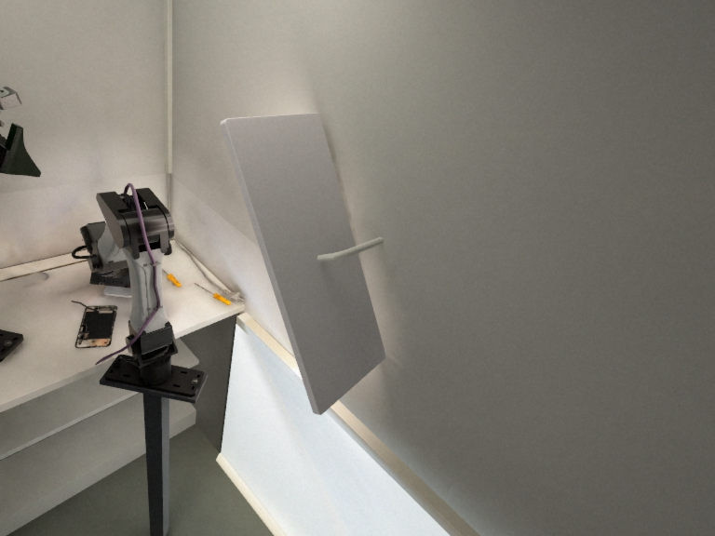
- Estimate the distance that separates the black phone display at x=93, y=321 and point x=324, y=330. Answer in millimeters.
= 665
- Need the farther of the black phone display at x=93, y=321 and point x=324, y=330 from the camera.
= black phone display at x=93, y=321
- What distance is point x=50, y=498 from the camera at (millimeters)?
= 1344
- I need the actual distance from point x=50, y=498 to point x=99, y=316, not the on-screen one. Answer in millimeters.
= 757
